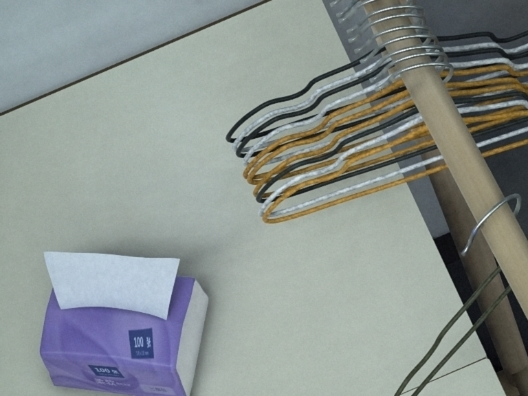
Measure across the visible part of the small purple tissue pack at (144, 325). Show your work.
Actual size ≈ 13.2 cm
Edges: (44, 320), (202, 329)
Apparent size = √((202 - 44)² + (329 - 320)²) = 158 px
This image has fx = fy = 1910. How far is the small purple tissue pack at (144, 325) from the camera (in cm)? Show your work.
Distance from the camera = focal length · actual size / apparent size = 1910 · 13.2 / 158 = 159.6 cm
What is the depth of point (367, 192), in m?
1.492
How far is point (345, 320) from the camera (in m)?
1.610
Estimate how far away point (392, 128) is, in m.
2.081
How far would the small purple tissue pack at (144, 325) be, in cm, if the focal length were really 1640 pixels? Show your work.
Distance from the camera = focal length · actual size / apparent size = 1640 · 13.2 / 158 = 137.0 cm
